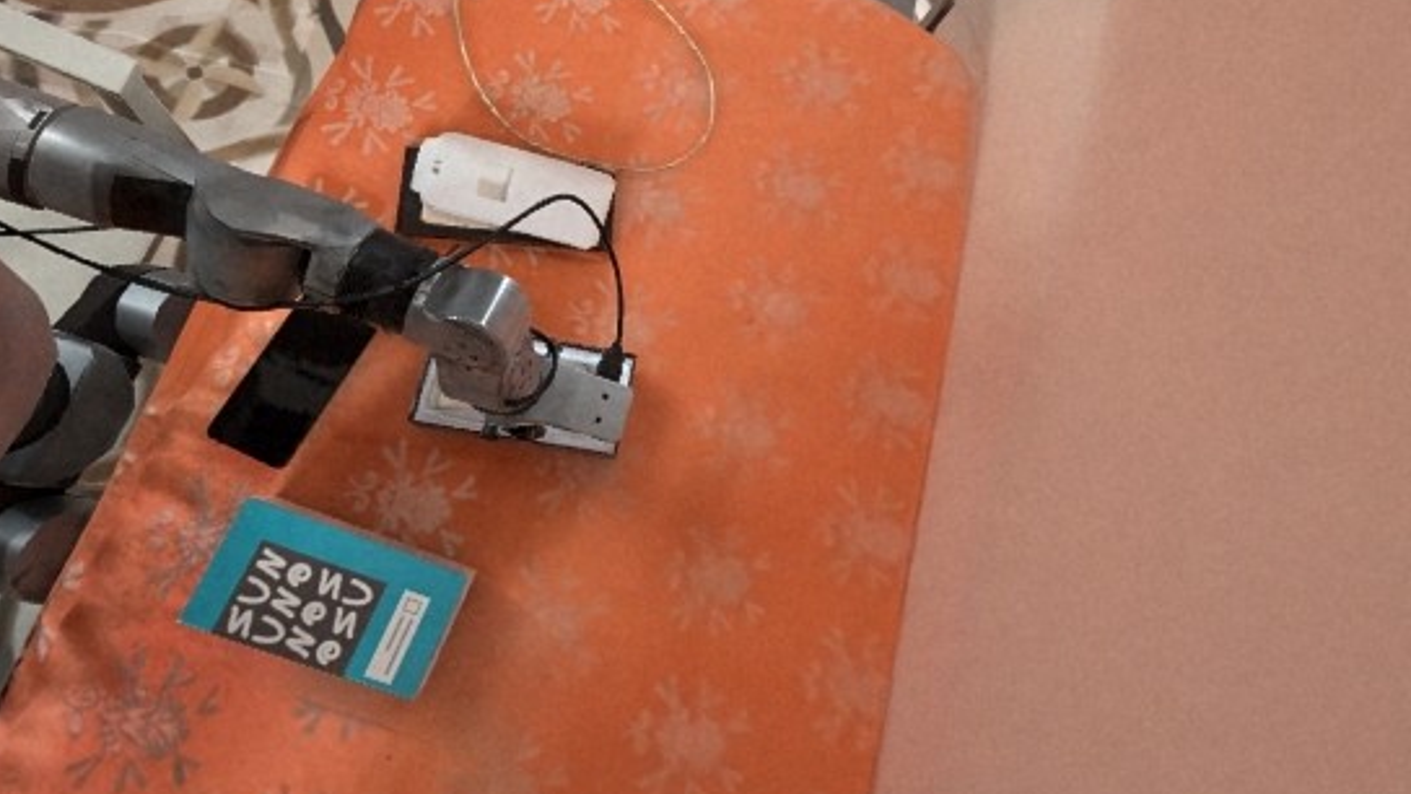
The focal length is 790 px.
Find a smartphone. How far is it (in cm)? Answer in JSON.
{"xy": [330, 354], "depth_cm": 72.2}
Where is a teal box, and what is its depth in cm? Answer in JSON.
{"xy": [322, 577], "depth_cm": 63.2}
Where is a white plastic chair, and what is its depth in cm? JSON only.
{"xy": [115, 71], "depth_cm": 84.3}
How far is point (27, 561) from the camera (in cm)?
69.6
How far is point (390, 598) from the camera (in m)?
0.64
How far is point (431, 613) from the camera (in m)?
0.65
